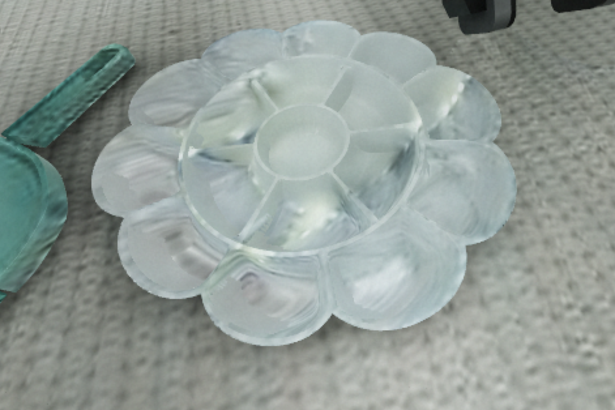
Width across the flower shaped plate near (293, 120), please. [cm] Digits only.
15.8
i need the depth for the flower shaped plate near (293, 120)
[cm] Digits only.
15.6
